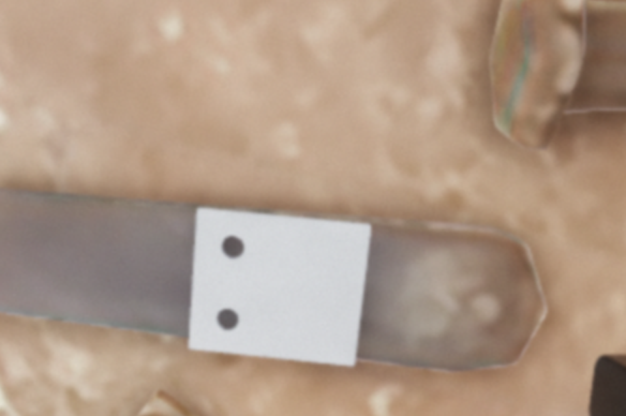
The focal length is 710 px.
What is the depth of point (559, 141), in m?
0.17
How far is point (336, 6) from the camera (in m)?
0.17
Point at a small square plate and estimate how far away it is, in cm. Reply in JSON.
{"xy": [280, 278], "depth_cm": 17.4}
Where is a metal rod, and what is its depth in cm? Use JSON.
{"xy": [576, 51], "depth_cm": 13.0}
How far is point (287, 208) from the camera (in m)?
0.18
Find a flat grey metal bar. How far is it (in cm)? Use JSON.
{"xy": [409, 287], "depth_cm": 17.5}
